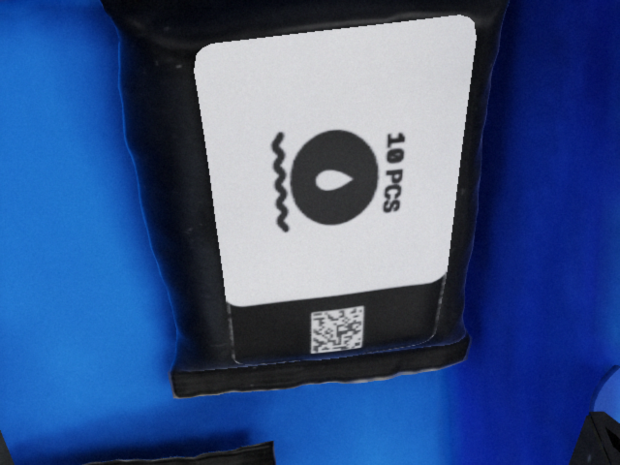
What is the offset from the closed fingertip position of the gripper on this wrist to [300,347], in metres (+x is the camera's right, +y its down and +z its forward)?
(0.001, 0.003, 0.032)

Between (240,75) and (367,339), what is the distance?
0.079 m

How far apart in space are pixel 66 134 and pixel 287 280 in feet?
0.216

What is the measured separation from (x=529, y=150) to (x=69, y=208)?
0.115m

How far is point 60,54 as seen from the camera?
16.5 centimetres

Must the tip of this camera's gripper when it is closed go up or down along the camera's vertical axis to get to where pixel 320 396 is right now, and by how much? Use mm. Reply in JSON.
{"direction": "down", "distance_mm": 27}

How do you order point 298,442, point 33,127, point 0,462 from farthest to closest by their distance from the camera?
point 298,442
point 33,127
point 0,462

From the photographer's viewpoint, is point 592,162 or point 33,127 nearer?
point 592,162

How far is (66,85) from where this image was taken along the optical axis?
168mm

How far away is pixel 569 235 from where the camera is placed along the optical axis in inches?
6.32

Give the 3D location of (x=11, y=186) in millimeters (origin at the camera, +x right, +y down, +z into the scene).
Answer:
(-74, -11, 175)

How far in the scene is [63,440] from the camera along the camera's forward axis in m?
0.211

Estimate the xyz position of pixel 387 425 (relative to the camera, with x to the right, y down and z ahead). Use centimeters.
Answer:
(2.6, 6.6, 24.0)

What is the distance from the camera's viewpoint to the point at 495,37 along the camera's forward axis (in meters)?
0.138

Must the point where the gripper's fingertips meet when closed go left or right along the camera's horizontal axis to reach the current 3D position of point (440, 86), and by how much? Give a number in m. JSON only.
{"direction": "right", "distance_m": 0.029}

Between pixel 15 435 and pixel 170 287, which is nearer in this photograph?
pixel 170 287

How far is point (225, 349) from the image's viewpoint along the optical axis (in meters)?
0.176

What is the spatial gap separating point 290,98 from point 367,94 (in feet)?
0.050

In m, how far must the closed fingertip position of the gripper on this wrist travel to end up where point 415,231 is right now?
0.040

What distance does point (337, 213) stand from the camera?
0.501 ft

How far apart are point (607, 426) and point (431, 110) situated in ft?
0.218

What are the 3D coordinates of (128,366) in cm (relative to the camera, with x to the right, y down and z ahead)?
(-5.3, 3.9, 20.5)

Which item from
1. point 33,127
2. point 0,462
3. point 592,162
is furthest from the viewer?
point 33,127

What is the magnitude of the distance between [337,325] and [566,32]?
8.4 cm

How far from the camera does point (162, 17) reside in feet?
0.424

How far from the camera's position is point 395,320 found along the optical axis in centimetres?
17.6
